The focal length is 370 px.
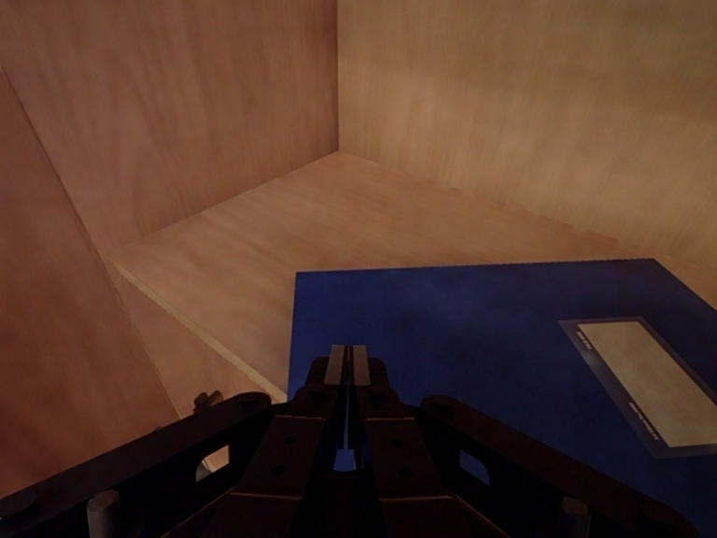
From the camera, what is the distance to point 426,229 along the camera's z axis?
0.428 meters

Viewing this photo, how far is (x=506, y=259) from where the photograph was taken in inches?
15.21

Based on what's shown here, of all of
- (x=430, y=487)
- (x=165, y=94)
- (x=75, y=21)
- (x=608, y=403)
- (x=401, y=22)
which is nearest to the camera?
(x=430, y=487)

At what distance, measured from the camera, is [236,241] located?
1.315 ft

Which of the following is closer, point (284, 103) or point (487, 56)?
point (487, 56)

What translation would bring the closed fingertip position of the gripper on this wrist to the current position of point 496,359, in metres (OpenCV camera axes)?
(0.092, 0.016, 0.092)

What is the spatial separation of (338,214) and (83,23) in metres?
0.279

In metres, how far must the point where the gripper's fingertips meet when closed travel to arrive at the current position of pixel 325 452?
0.059

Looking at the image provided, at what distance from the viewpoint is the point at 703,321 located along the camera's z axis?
0.269 meters

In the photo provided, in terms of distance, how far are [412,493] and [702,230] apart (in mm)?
457

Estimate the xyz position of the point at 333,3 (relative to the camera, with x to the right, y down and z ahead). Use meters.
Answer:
(-0.032, -0.344, 0.483)

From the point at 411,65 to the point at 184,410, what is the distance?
57.8 cm

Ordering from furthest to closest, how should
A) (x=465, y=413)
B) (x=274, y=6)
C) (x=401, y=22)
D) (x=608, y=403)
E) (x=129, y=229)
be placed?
(x=401, y=22)
(x=274, y=6)
(x=129, y=229)
(x=608, y=403)
(x=465, y=413)

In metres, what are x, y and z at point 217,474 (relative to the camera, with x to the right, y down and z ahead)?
(-0.039, 0.056, 0.102)

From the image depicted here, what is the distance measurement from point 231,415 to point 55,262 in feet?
1.161

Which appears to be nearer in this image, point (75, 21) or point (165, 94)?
point (75, 21)

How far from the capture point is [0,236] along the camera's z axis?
12.04 inches

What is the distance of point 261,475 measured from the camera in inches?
2.66

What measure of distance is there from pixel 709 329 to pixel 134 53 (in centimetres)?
50.7

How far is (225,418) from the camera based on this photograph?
0.308 feet

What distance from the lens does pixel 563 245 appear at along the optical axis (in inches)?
16.09

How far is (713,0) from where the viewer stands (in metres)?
0.294

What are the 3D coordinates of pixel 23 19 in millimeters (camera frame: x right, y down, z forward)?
(-240, -179, 268)

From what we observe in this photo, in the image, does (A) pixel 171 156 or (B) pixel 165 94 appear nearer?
(B) pixel 165 94

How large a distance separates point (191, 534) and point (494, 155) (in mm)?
479

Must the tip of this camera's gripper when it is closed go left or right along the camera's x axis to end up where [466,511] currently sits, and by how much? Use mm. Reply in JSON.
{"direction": "right", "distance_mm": 24}

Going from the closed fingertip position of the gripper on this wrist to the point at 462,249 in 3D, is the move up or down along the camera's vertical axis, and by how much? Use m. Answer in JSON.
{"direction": "up", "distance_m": 0.062}
